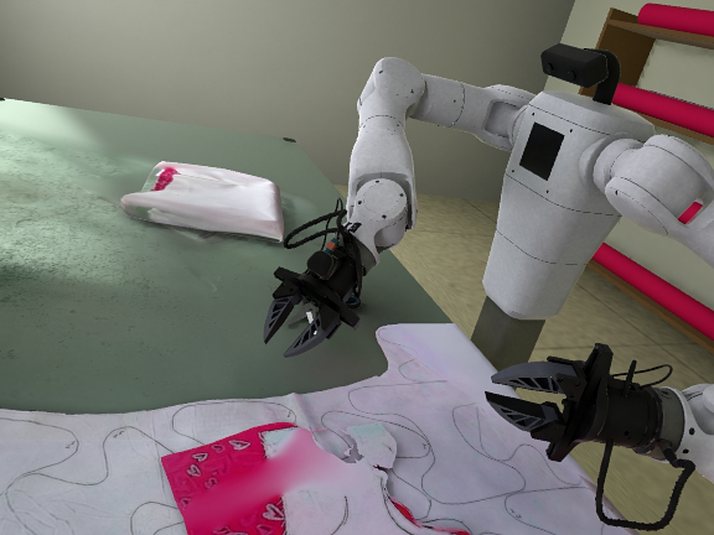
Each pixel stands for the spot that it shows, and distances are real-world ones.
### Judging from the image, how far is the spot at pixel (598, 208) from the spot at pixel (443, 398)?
42.7 cm

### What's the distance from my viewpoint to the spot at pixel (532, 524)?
72.4 cm

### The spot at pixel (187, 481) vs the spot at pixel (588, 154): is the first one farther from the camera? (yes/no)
no

